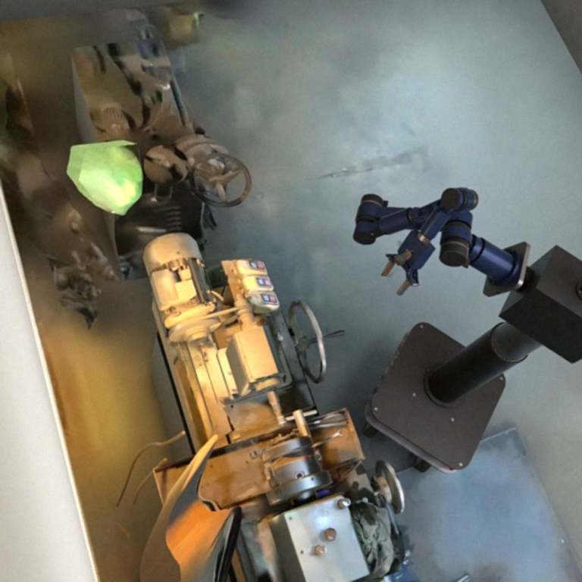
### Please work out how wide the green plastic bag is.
0.26 metres

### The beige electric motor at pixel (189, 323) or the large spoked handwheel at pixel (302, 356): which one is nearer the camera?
The beige electric motor

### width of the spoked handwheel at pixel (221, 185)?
0.25 metres

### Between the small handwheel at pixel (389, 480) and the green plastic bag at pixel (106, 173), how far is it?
1.48 metres

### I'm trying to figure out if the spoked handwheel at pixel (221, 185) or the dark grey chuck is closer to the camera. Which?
The dark grey chuck

